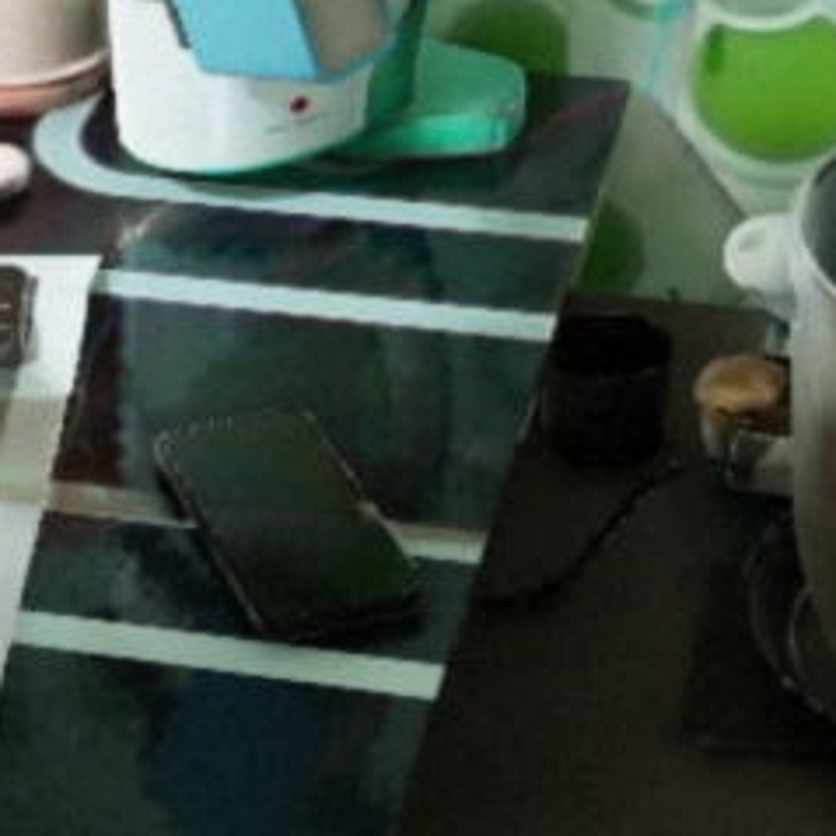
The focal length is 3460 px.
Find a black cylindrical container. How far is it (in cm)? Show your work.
Location: (599, 355)
Edges: (596, 468), (617, 311)
Size in pixels = √((617 - 596)² + (468 - 311)²) = 158 px
Real size ≈ 8.2 cm
Distance from the camera = focal length × real size / size in pixels = 3460 × 8.2 / 158 = 179.6 cm
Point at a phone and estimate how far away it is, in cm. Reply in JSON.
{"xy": [288, 519], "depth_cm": 142.3}
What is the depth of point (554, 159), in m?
1.72
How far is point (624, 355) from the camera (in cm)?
172.0
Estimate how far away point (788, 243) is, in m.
1.49
